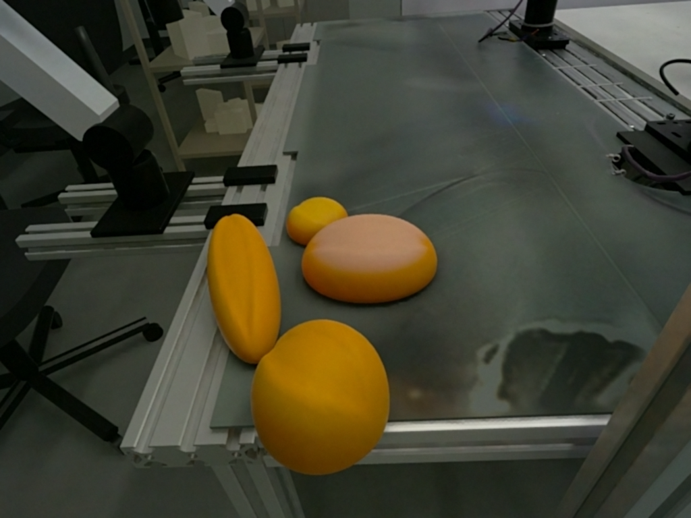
Operator: Between the spot at (512, 257) and the spot at (209, 423), which is nearer the lens?
Robot: spot at (209, 423)
Operator: How far is the spot at (209, 423) away from the spot at (180, 426) in meters?
Robot: 0.019
Operator: Let me know the depth of the spot at (167, 252). Answer in meters.
Robot: 0.488
Operator: How far from the spot at (514, 233) is the spot at (167, 252) in meters?
Robot: 0.370
Operator: Can you tell how far the spot at (487, 390) is from the camera in meters?
Robot: 0.288
Operator: If I'm looking through this camera, how far away is the spot at (514, 233) in meters?
Robot: 0.417
Operator: How much distance separates the camera from the spot at (180, 426) in meters?
Robot: 0.291
Operator: Compute the depth of the spot at (366, 313) in camera coordinates. Answer in meters.
Robot: 0.349
